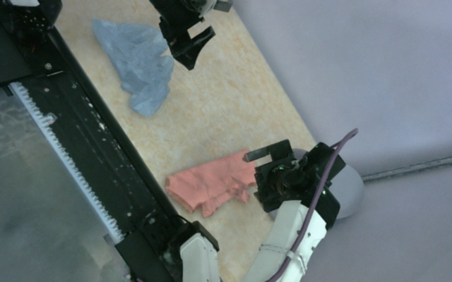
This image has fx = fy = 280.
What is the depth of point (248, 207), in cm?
89.7
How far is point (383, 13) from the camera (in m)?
0.862
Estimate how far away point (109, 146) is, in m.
0.702
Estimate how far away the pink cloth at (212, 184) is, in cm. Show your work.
Actual size ~ 13.3 cm
Edges: (205, 162), (220, 205)
Apparent size = sqrt((220 - 205)**2 + (205 - 162)**2) = 46 px
Depth = focal length * actual size / apparent size = 280 * 13.3 / 46 = 81.0 cm
